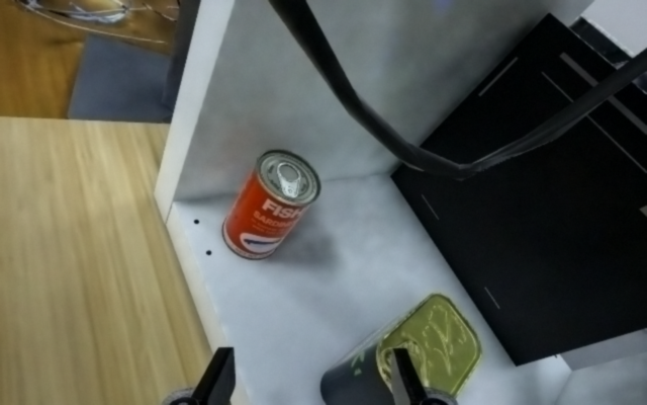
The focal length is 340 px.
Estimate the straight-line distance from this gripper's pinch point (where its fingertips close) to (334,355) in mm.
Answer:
121

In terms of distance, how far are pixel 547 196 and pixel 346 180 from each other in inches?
8.65

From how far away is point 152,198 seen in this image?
1.081 feet

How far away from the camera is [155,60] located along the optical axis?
0.637m

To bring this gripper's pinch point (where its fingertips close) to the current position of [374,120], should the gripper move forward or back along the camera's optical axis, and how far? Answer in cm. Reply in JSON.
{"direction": "back", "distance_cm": 9.5}

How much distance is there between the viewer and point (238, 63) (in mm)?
208

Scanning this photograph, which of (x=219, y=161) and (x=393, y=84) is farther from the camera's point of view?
(x=393, y=84)

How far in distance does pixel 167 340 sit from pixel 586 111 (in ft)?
0.959

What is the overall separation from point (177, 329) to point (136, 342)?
2.9cm

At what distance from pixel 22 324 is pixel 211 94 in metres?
0.202

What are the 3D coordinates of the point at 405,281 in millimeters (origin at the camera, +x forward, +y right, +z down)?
(376, 92, 89)

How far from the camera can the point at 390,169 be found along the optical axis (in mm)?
486

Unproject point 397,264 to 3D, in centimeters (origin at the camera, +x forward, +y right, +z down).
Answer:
(38.6, 8.5, 7.2)

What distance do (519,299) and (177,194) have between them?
0.370 metres

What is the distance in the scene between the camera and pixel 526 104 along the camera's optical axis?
34.7cm

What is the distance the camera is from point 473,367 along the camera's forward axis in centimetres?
23.9

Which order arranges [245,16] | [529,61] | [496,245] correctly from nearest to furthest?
[245,16], [529,61], [496,245]

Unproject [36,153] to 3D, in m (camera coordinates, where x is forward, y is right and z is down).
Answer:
(0.300, -0.257, -0.044)

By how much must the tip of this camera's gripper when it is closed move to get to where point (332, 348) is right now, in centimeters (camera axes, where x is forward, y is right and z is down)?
(11.2, 1.2, 4.5)

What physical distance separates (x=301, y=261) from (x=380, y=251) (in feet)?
0.350

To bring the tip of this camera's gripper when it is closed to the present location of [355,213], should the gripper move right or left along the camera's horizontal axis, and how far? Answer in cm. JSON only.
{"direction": "right", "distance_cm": 4.3}

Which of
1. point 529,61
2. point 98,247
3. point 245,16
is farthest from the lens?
point 529,61

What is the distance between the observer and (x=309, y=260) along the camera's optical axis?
0.328m

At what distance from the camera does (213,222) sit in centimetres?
30.1

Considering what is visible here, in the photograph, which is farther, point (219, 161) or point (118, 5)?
point (118, 5)

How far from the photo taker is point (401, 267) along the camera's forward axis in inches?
15.21
